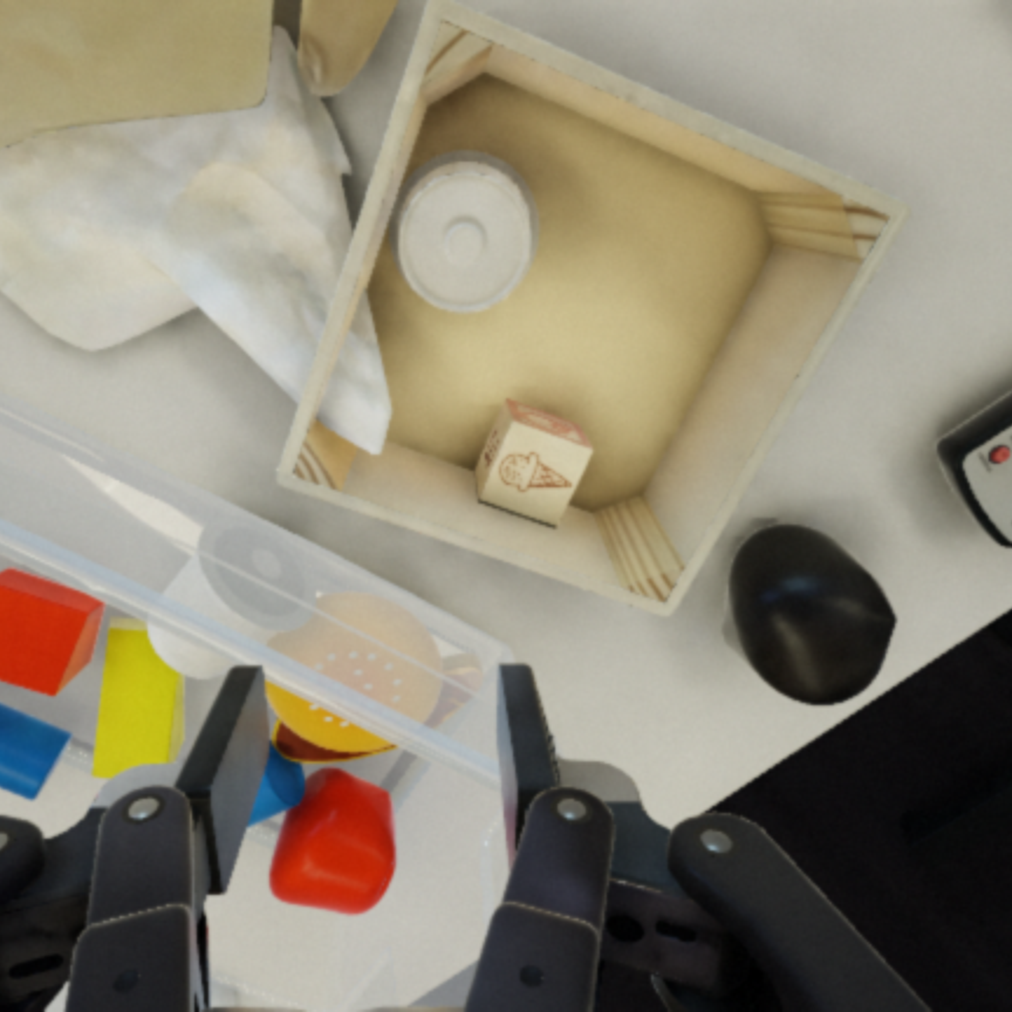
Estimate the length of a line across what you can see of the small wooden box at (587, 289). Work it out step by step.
Real span ~ 13.1 cm
Edge pixels: (472, 550), (673, 98)
Span in the image = sqrt((673 - 472)**2 + (550 - 98)**2) = 495 px
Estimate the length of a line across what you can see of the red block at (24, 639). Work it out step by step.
Real span ~ 4.0 cm
Edge pixels: (10, 683), (44, 581)
Span in the image = sqrt((44 - 10)**2 + (683 - 581)**2) = 108 px
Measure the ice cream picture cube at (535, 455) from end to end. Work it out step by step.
Real span ~ 4.0 cm
Edge pixels: (511, 515), (553, 414)
Span in the image = sqrt((553 - 511)**2 + (515 - 414)**2) = 109 px
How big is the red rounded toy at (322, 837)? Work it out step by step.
Real span ~ 5.1 cm
Edge pixels: (281, 827), (395, 856)
Span in the image = sqrt((395 - 281)**2 + (856 - 827)**2) = 118 px
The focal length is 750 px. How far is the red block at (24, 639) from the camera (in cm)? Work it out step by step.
Depth = focal length * real span / span in the image = 750 * 4.0 / 108 = 27.8 cm
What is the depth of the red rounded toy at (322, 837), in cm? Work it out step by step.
Depth = focal length * real span / span in the image = 750 * 5.1 / 118 = 32.4 cm
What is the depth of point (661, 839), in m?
0.11
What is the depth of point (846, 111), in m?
0.24
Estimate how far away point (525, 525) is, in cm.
25.4
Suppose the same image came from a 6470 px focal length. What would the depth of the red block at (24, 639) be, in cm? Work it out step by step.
Depth = focal length * real span / span in the image = 6470 * 4.0 / 108 = 239.6 cm
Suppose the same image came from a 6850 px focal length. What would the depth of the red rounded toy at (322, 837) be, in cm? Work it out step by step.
Depth = focal length * real span / span in the image = 6850 * 5.1 / 118 = 296.1 cm
